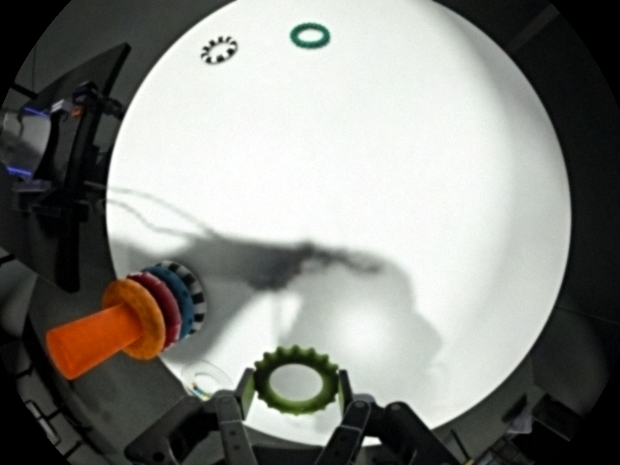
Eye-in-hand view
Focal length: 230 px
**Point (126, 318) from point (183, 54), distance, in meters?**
I'd say 0.404 m.

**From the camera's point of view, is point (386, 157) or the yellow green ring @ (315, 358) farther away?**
Point (386, 157) lies farther out.

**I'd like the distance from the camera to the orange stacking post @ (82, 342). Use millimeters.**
95 mm or so.

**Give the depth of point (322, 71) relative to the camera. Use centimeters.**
Somewhere near 26.7 cm.

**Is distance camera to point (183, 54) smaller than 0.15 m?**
No

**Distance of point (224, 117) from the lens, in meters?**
It's 0.267 m away.

